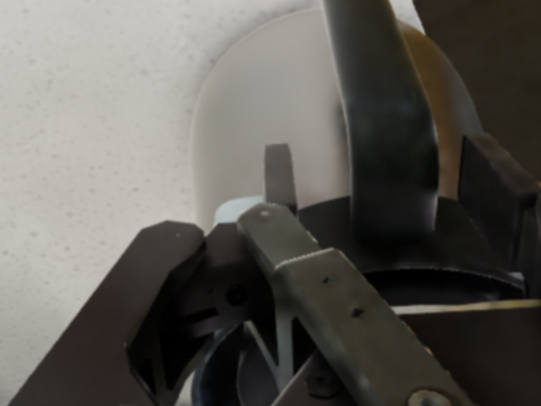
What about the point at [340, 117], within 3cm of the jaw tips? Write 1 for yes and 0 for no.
0
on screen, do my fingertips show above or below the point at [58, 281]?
above
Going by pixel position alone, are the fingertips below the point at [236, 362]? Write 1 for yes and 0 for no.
0
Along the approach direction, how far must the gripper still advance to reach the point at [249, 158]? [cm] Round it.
5cm
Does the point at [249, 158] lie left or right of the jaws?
left
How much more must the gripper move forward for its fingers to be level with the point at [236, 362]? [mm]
26mm
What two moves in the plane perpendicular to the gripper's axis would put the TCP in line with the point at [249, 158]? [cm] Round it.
left 4cm and down 2cm
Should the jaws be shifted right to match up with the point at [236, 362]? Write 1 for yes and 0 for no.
0
